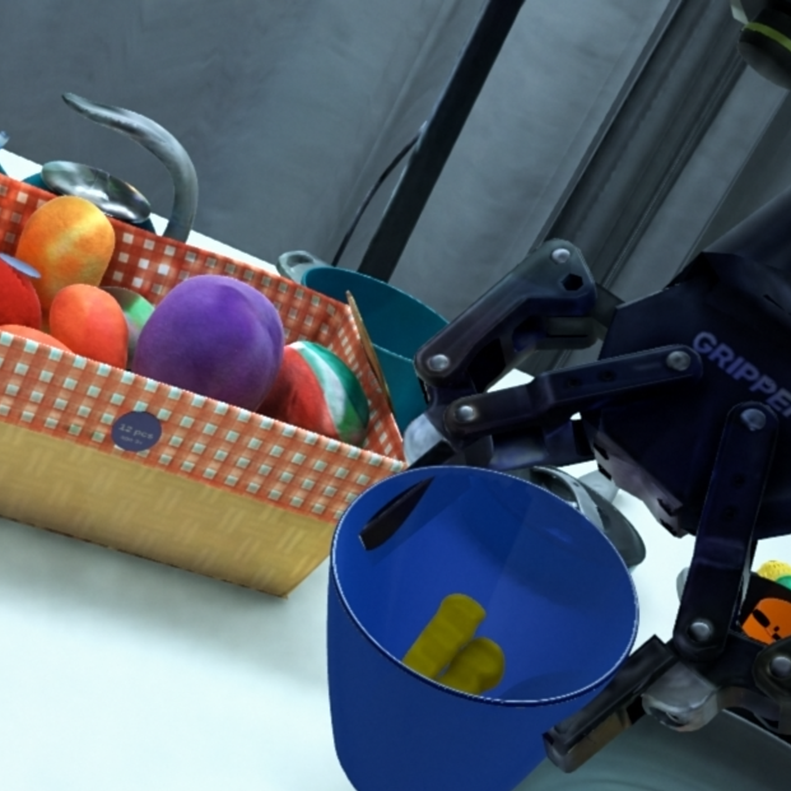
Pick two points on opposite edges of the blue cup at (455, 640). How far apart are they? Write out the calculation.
Real size ≈ 7.7 cm
Opposite edges: (326, 640), (635, 640)
Size in the image = 635 - 326 = 309 px
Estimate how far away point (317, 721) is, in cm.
56.9
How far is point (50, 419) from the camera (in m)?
0.56
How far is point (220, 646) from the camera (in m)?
0.59
